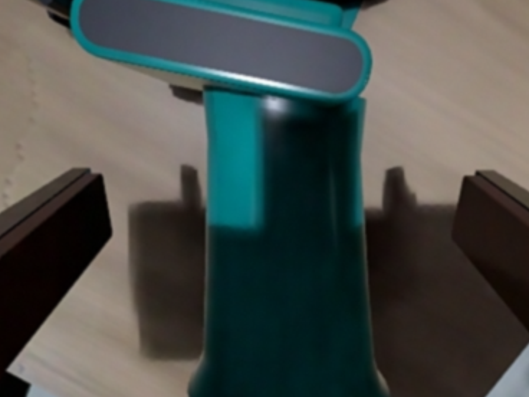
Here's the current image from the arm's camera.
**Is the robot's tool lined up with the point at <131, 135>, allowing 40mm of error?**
No.

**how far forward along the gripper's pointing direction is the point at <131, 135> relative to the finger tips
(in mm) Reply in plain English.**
The approach-axis offset between the TCP and the point at <131, 135> is 77mm.

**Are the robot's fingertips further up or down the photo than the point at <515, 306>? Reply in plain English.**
In the photo, the robot's fingertips appear further up.

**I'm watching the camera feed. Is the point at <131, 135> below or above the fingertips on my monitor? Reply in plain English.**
The point at <131, 135> appears above the fingertips in the photo.

